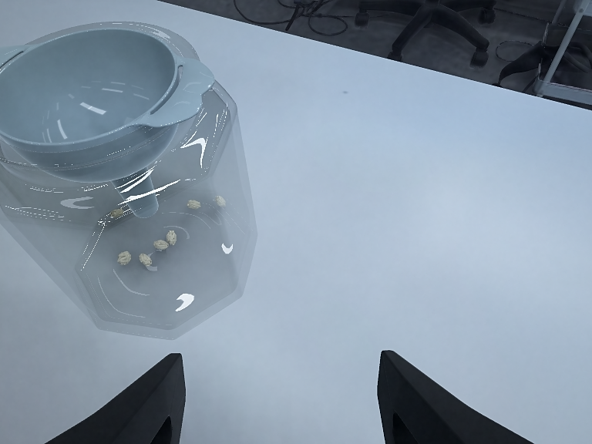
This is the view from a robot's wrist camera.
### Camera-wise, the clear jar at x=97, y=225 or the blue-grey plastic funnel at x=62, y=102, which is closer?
The clear jar is nearer the lens.

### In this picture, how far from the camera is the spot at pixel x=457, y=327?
25.8 cm.

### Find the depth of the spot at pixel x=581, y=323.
Its depth is about 25.8 cm.

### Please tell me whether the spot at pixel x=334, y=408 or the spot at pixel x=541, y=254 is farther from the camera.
The spot at pixel x=541, y=254 is farther.

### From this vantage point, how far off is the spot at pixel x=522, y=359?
About 24.6 cm from the camera.

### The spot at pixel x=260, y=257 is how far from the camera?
About 29.1 cm.

